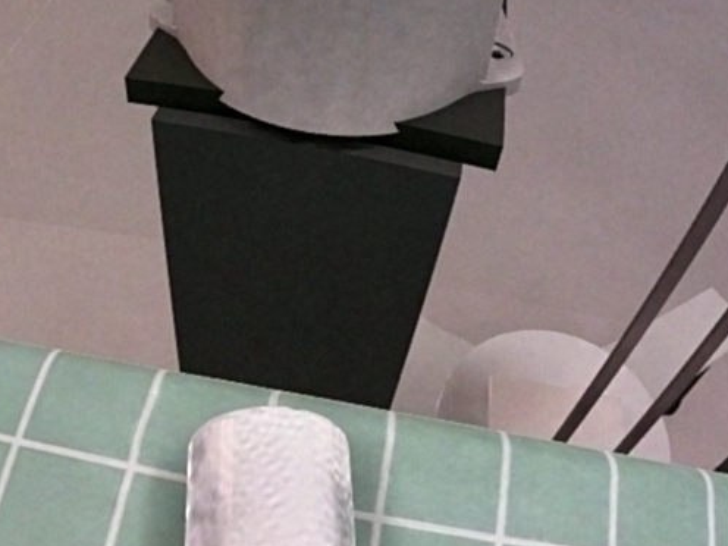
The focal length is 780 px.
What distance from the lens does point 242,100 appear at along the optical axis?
32.9 cm

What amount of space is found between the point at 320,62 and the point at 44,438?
181mm

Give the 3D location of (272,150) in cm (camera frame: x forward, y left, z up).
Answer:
(34.1, 4.0, 5.5)

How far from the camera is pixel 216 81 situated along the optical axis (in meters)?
0.33

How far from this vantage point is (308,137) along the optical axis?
13.40 inches

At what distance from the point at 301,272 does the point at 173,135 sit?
0.10 meters

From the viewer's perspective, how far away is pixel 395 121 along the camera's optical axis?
331 mm

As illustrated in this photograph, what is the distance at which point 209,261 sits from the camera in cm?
40.7

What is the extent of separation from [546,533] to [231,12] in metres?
0.24

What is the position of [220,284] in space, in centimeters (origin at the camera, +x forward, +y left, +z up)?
(42.0, 7.8, -0.6)

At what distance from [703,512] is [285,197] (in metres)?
0.23

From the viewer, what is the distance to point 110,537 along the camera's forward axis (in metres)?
0.21

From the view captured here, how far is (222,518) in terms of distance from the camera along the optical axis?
0.18 meters

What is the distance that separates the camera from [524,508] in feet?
0.78

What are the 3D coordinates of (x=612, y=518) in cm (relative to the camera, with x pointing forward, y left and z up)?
(23.8, -8.4, -7.8)

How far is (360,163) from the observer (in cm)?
33.9
